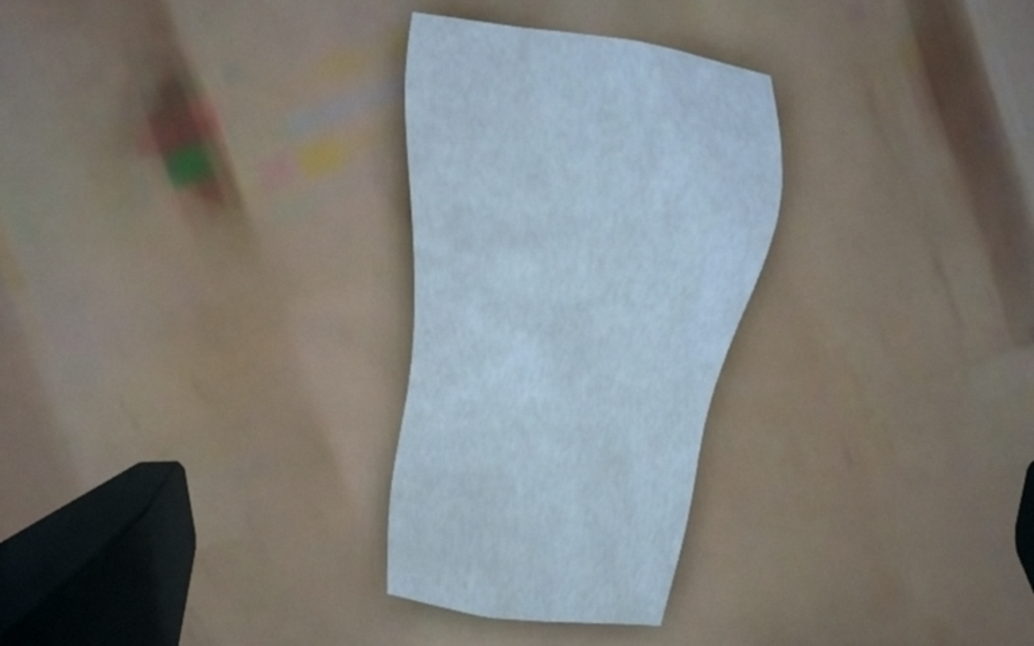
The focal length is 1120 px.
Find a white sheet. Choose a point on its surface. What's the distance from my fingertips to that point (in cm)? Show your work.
Where the fingertips would meet: pixel (614, 519), depth ≈ 11.2 cm
White sheet: pixel (598, 277), depth ≈ 19.7 cm
Forward = object depth − fingertip depth = 19.7 − 11.2 = 8.5 cm
Right of the fingertips ≈ 0.5 cm
Down from the fingertips ≈ -2.7 cm
Straight-line distance = √(forward² + right² + down²) = √(8.5² + 0.5² + (-2.7)²) = 8.9 cm
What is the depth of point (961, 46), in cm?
19.8
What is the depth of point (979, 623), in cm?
20.6
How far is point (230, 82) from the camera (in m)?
0.197
